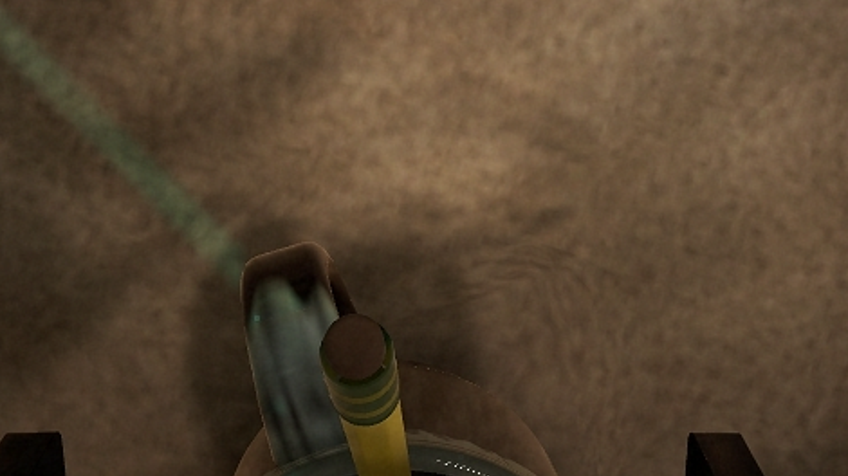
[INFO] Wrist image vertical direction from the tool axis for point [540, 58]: up
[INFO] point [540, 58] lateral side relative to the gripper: right
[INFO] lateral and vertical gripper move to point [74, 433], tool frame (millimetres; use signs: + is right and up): -73, -49
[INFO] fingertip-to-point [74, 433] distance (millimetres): 127
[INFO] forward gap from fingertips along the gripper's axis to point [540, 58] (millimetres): 111
